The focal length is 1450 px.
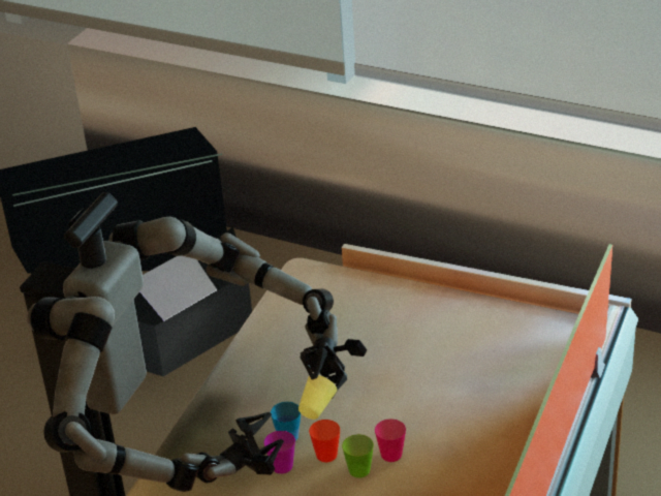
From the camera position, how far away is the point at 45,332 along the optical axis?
328.6 cm

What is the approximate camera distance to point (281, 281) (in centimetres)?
367.0

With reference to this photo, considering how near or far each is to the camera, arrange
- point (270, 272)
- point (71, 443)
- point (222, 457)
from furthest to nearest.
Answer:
point (270, 272)
point (222, 457)
point (71, 443)

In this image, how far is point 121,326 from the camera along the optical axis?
348.0 cm

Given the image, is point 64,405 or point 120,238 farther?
point 120,238

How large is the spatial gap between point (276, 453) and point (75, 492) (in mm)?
740

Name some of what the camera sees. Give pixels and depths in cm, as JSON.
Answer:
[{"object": "yellow plastic cup", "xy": [321, 396], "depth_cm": 346.4}, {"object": "green plastic cup", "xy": [355, 447], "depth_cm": 357.8}, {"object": "red plastic cup", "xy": [322, 433], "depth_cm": 362.8}, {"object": "pink plastic cup", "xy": [389, 428], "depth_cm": 361.0}]

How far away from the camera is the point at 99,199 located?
3.33 metres

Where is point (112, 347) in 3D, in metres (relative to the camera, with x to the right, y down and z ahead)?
(-0.519, 0.237, 3.455)

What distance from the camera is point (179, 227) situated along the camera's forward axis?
3464 mm

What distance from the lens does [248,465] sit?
330.3 cm

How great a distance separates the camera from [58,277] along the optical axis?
3.48 metres

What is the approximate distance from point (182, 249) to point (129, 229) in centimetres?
13.4

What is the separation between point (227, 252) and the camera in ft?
12.09

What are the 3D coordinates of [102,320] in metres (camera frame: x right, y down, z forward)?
(-0.501, 0.160, 3.194)

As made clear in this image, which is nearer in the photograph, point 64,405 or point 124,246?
point 64,405

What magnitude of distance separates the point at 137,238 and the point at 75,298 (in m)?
0.24

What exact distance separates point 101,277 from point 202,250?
0.34 metres
